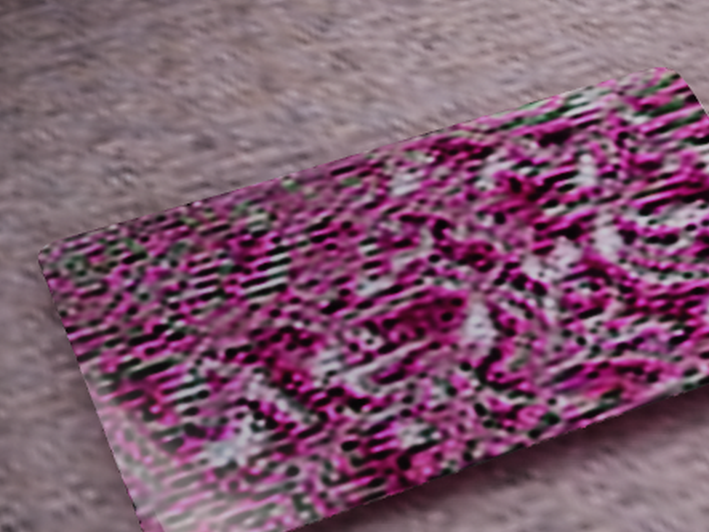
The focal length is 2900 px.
What's the distance to the spot at (687, 10) from the camera position? Measure in m. Tell me briefly.
=> Along the camera's viewing axis, the spot at (687, 10) is 0.391 m out.
How much distance separates the camera from the pink patterned rectangle at (421, 342)? Measure in m. Tell me briefly.
=> The range from the camera to the pink patterned rectangle at (421, 342) is 0.347 m.
Need depth of the spot at (157, 342) from the camera. Measure in m. Tell me briefly.
=> Measured from the camera, the spot at (157, 342) is 0.350 m away.
Find the real distance, not the image one, between the spot at (687, 10) and the pink patterned rectangle at (421, 342). Measure in m. Tell me briefly.
=> Going straight from the spot at (687, 10) to the pink patterned rectangle at (421, 342) covers 0.072 m.
Roughly how far is the spot at (128, 148) from the spot at (223, 241) in the actual scene? Measure in m. Tell me briefly.
=> The real-world distance between the spot at (128, 148) and the spot at (223, 241) is approximately 0.025 m.
